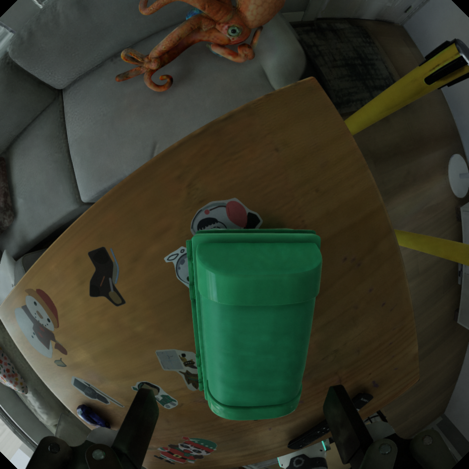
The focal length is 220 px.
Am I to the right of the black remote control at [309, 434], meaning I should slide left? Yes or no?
No
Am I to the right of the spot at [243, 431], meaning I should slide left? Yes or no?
No
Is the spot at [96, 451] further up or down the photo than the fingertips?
Down
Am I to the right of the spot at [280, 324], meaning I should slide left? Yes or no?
No
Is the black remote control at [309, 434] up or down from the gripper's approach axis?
Down
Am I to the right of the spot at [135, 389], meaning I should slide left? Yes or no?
Yes
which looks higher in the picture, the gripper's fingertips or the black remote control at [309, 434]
The gripper's fingertips
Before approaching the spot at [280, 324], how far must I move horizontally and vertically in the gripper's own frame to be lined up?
Right by 1.9 cm, then up by 3.5 cm
